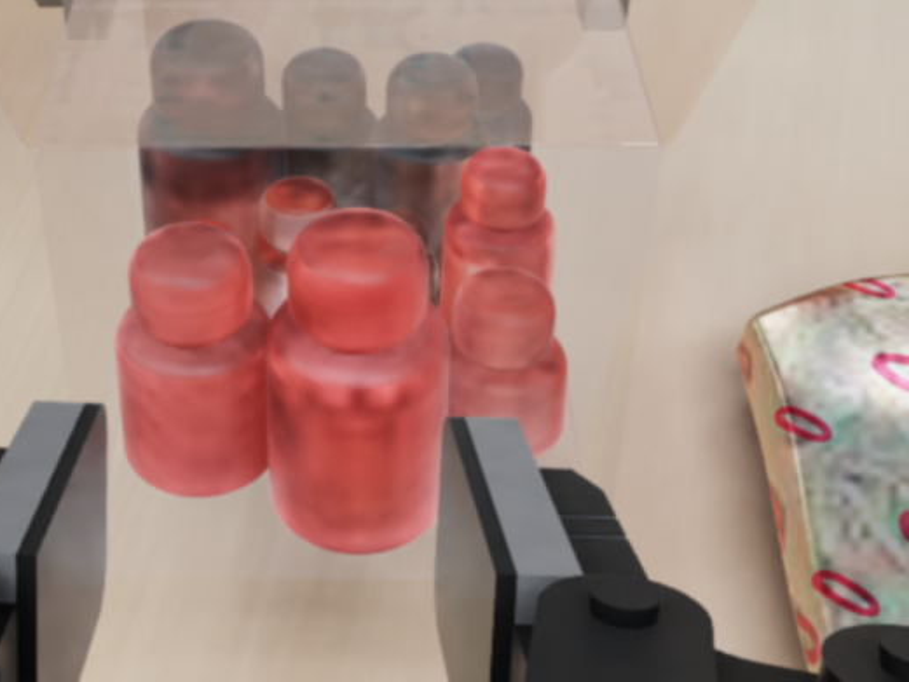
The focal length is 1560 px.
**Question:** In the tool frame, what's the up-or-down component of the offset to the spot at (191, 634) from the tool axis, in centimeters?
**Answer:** 10.1cm down

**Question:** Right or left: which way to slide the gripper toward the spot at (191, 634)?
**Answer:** Left

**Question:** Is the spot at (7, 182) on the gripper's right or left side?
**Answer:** Left

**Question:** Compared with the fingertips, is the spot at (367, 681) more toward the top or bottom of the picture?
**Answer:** Bottom

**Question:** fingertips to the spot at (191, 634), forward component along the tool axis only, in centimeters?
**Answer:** 16.8cm

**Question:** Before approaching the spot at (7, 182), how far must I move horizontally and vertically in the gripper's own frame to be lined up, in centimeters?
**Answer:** 7.8cm left and 2.5cm down

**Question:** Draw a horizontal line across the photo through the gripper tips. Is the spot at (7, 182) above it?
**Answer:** Yes

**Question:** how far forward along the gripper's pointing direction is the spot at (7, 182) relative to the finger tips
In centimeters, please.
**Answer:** 27.2cm

